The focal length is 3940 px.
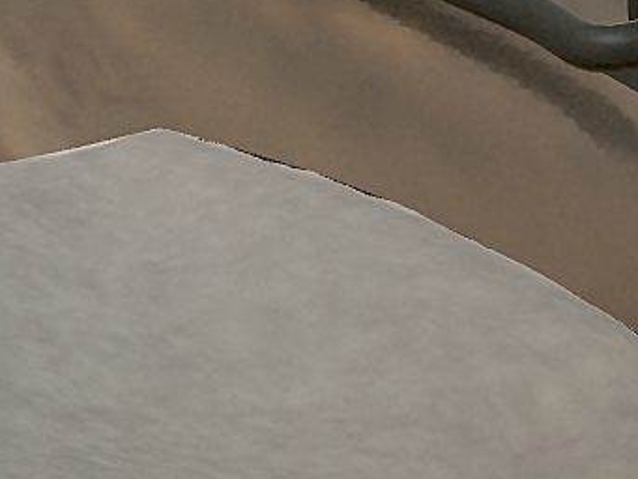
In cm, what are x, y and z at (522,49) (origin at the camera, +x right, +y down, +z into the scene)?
(2.8, -2.6, 54.6)

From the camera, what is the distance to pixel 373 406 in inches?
10.23

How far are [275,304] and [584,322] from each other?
0.069 ft

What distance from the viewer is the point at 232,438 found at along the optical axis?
26.0cm

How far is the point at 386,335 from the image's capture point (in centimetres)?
26.2

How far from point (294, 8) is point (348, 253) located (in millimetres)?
293

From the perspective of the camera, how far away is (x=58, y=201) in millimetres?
277

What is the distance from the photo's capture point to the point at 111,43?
1.810ft

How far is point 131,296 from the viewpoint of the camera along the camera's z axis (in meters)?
0.27

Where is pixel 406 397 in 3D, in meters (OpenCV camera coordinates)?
(0.006, 0.010, 0.260)

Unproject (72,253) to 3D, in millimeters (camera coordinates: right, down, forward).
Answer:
(-17, 1, 272)

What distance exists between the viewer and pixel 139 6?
1.835ft

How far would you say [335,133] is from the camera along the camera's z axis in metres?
0.53

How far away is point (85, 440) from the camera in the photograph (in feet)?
0.85
